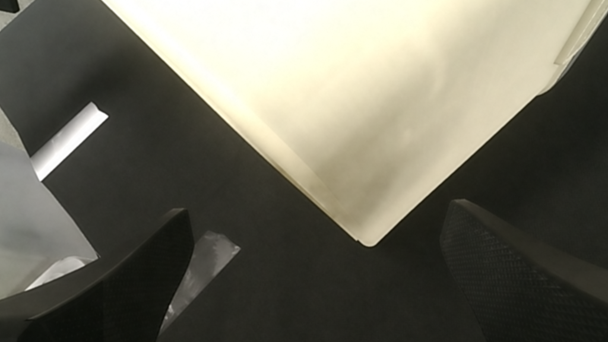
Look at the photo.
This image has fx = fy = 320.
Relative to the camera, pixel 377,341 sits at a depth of 25 centimetres.
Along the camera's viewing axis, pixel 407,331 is 24 centimetres out.
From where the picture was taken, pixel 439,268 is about 26 centimetres away.
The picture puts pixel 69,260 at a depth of 56 centimetres.
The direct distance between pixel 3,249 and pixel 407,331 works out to 100 centimetres.
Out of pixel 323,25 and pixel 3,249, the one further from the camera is pixel 3,249.
